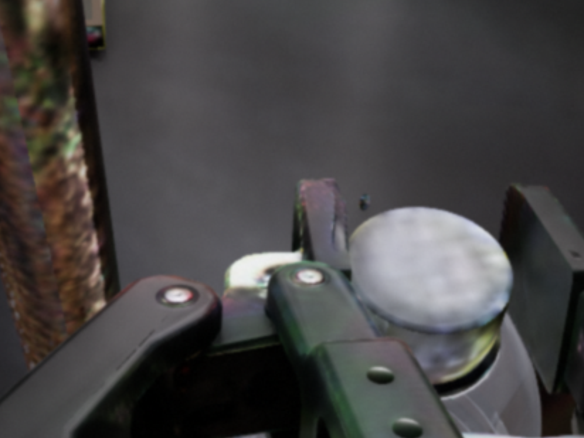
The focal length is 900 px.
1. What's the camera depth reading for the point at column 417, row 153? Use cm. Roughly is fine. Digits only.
53
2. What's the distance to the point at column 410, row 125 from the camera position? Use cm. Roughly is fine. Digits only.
54
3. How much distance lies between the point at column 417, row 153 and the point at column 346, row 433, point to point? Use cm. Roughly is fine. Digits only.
45
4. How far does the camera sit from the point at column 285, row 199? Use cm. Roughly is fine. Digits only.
50
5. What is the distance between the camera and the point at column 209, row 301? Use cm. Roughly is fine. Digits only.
12
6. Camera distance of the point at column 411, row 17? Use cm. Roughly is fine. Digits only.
62
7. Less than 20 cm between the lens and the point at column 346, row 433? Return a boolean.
True
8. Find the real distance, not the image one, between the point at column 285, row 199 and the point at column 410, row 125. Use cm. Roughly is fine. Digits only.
10
